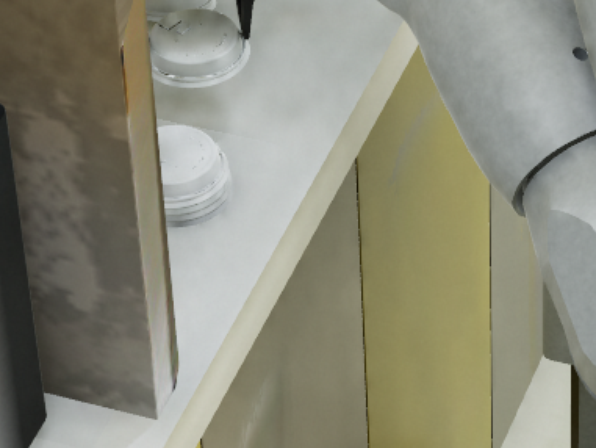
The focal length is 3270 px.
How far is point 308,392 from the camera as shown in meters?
2.658

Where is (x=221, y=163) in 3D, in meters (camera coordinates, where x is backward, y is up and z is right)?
(-2.477, 0.046, -0.058)

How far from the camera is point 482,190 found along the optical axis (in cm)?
306.6

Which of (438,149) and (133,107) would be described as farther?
(438,149)

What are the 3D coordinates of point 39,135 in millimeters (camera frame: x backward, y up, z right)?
(-2169, 59, -171)

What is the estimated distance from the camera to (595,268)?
1.908 meters

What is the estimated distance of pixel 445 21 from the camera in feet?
6.567

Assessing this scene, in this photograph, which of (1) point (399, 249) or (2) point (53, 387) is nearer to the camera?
(2) point (53, 387)

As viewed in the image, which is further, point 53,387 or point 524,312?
point 524,312

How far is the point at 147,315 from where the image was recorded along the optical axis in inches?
88.40

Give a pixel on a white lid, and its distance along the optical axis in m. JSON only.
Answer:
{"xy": [177, 60], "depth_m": 2.493}

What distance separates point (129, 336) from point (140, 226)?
0.103 m

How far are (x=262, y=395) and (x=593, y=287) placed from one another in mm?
667

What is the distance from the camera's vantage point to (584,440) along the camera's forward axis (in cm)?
269.1

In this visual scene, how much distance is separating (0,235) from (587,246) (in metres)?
0.431

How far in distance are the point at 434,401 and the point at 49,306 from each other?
2.773 feet

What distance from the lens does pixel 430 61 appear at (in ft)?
6.623

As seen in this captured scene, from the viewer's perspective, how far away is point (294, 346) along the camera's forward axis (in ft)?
8.512
